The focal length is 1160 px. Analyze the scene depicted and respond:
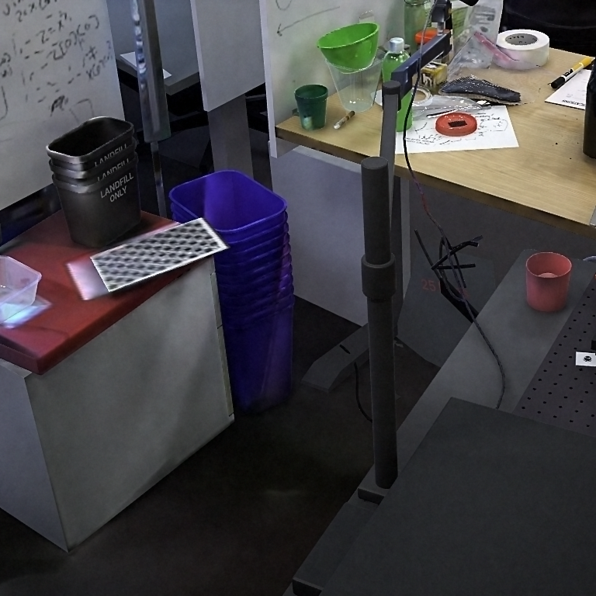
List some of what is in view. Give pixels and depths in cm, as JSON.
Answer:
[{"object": "red cup", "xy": [543, 289], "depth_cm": 198.9}, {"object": "black bins", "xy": [91, 181], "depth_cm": 252.8}, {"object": "clear plastic bag", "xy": [486, 64], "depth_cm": 276.1}, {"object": "white perforated panel", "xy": [164, 249], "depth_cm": 256.6}, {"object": "clear plastic container", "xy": [351, 83], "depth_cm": 265.5}, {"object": "dark green cup", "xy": [313, 120], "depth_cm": 264.1}]

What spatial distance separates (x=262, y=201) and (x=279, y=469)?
25.84 inches

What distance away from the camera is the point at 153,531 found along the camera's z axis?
2.67 meters

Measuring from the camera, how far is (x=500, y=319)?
2.01 m

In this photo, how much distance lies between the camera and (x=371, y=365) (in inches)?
60.70

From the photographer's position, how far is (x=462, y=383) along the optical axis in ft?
6.15

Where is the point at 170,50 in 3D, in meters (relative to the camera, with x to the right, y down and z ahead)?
(-0.345, -0.667, 3.122)

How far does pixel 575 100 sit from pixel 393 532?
1.51m

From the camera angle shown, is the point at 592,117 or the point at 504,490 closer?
the point at 504,490

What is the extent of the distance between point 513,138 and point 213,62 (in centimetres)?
84.6

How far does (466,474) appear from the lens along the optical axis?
1.57 metres

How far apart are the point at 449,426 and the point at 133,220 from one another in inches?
49.07

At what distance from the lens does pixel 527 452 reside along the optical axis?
1602 millimetres

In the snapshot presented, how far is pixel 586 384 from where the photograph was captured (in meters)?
1.83

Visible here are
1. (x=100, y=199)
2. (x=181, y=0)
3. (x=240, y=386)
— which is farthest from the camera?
(x=181, y=0)

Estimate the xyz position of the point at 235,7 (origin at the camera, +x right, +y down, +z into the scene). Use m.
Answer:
(-0.160, -0.745, 2.965)

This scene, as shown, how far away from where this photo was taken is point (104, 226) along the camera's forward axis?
102.58 inches

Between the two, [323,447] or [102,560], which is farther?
[323,447]
